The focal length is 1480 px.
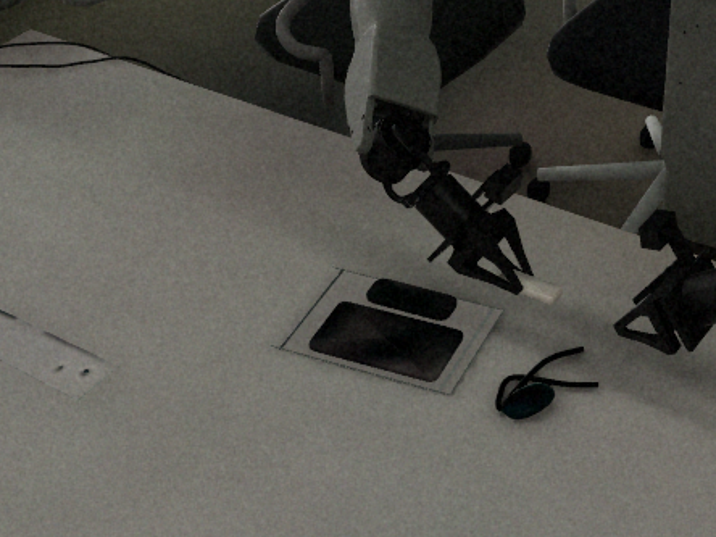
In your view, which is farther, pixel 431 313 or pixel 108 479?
pixel 431 313

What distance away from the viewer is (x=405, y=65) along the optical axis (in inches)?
68.49

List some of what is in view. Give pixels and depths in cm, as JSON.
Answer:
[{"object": "thin rectangular sheet", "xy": [323, 300], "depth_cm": 188.6}, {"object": "white rectangular block", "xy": [544, 295], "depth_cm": 167.2}]

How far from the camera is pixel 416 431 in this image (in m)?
1.686

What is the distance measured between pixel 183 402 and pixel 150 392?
0.045m

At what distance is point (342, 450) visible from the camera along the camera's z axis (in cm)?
166.9

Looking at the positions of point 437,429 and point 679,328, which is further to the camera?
point 437,429

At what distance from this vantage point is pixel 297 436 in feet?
5.552

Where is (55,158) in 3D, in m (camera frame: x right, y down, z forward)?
(-0.445, -0.162, 2.198)

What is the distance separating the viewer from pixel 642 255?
1926mm

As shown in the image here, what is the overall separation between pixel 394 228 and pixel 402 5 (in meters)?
0.341

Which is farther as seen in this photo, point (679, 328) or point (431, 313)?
point (431, 313)

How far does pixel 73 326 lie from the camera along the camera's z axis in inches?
73.93

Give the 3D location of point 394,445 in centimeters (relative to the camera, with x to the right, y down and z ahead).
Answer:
(4.1, 20.0, 167.0)

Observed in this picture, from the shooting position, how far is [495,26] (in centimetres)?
305.6

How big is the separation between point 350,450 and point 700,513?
0.390 meters

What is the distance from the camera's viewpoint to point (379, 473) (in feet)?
5.370

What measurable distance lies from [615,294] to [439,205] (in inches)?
12.27
